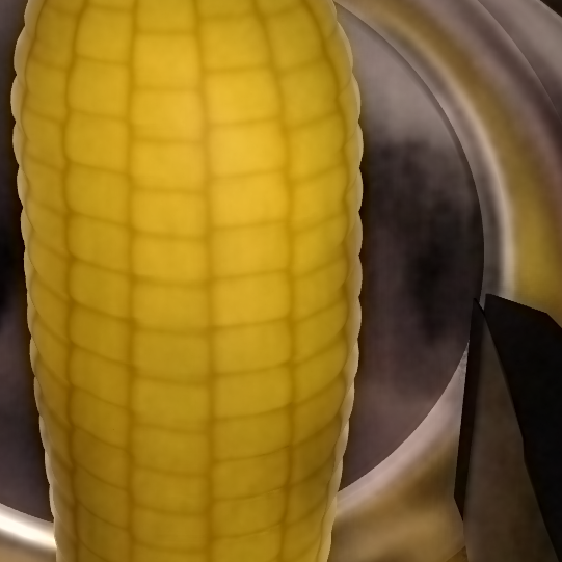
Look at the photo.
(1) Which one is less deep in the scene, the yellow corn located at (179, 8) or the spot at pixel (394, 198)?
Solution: yellow corn located at (179, 8)
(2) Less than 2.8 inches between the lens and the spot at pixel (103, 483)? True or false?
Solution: false
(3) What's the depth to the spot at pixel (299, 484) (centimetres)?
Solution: 11.7
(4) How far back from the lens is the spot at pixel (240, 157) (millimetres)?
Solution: 98
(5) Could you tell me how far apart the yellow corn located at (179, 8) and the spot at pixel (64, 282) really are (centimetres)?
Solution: 2.7
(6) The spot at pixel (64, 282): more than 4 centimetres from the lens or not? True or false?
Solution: true
